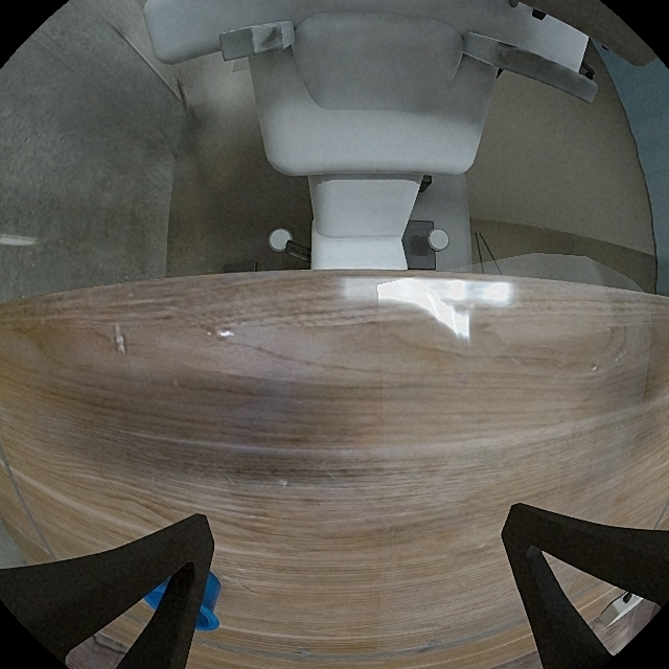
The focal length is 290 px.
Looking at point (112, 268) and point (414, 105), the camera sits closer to point (414, 105).
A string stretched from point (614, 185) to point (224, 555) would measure 204.9 cm.
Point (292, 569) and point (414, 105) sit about 50.1 cm from each other.
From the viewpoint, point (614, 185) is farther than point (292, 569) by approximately 74.0 cm.
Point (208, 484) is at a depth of 18.2 cm.
